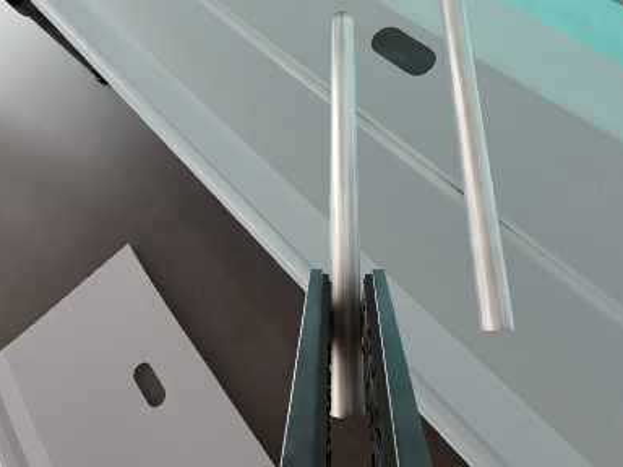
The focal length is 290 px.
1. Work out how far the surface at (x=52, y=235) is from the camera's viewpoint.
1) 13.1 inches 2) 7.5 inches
1) 13.1 inches
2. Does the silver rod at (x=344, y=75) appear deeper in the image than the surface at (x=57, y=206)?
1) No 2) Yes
1) No
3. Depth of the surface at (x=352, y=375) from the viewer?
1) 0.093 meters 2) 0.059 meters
1) 0.093 meters
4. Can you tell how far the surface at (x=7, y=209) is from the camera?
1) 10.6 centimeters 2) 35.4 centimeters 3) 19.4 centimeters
2) 35.4 centimeters
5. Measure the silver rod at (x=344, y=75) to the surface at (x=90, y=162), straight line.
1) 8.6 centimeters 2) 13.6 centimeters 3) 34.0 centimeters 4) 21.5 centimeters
3) 34.0 centimeters
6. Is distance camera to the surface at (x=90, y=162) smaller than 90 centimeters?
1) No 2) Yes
2) Yes
